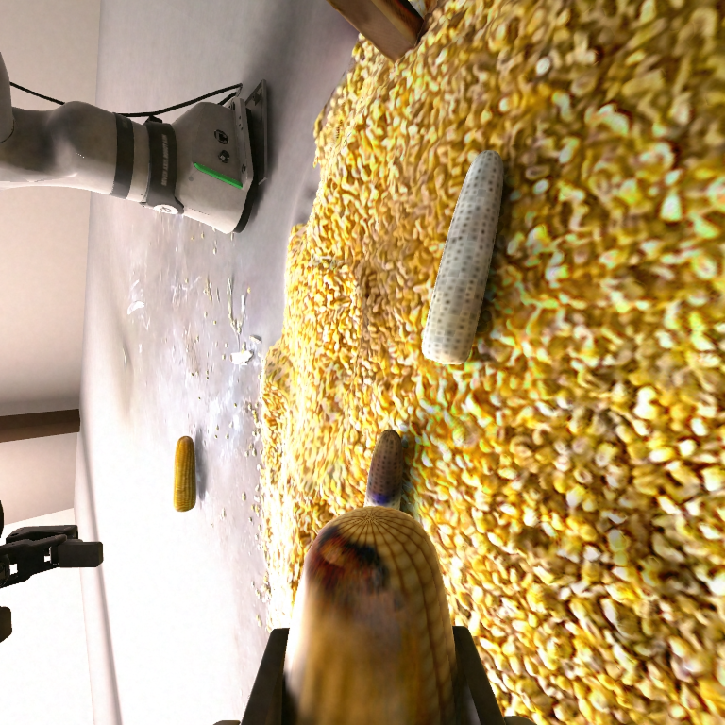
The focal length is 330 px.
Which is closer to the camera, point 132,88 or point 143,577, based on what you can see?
point 132,88

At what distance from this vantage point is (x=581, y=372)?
0.653 feet

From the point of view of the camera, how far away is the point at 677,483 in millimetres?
182

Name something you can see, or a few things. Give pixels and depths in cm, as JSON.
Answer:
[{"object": "corn ear", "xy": [185, 458], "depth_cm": 85.6}, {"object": "pale bare cob", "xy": [382, 482], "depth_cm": 26.9}, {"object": "white shelled cob", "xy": [466, 229], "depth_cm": 20.8}]

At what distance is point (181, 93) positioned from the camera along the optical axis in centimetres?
88.6

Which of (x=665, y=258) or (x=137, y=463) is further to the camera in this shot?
(x=137, y=463)

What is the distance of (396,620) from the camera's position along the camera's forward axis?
0.085 meters

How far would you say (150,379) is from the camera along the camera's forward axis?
4.053 ft

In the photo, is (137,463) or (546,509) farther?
(137,463)

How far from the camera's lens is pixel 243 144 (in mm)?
556

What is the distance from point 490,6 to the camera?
9.55 inches

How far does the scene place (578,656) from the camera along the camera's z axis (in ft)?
0.671

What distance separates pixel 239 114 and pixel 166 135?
5.25 inches

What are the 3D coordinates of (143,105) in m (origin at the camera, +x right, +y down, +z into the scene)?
(-0.779, -0.913, 1.183)

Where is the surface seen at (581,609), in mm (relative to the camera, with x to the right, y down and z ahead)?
(133, 149, 201)

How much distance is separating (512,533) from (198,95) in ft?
3.508

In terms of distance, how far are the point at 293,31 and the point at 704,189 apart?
607mm

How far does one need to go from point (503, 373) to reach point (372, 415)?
145mm
